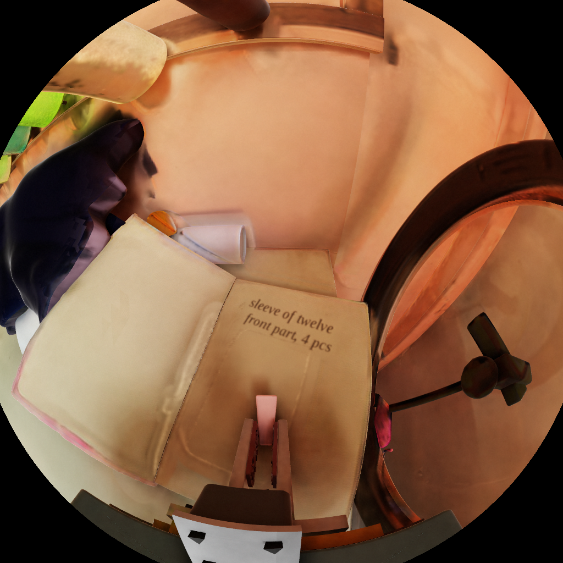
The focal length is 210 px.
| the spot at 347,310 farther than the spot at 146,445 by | 9 centimetres |
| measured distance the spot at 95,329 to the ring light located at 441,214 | 29 centimetres |
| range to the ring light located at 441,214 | 13 centimetres |
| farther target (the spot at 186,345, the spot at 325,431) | the spot at 186,345 |
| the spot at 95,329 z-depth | 12 centimetres |
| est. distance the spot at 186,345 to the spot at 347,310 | 15 centimetres |
